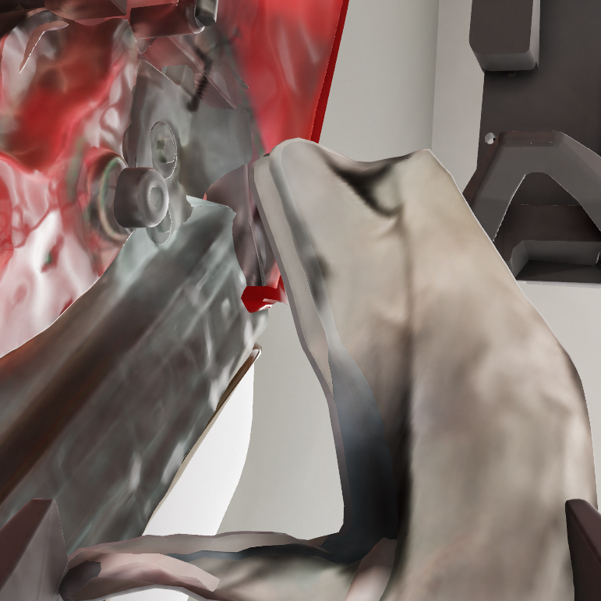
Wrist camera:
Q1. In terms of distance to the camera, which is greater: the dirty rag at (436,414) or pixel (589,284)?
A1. Pixel (589,284) is further away.

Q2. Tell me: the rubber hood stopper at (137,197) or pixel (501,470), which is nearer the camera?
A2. Pixel (501,470), I think.

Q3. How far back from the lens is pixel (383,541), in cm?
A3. It's 12.4 centimeters away.

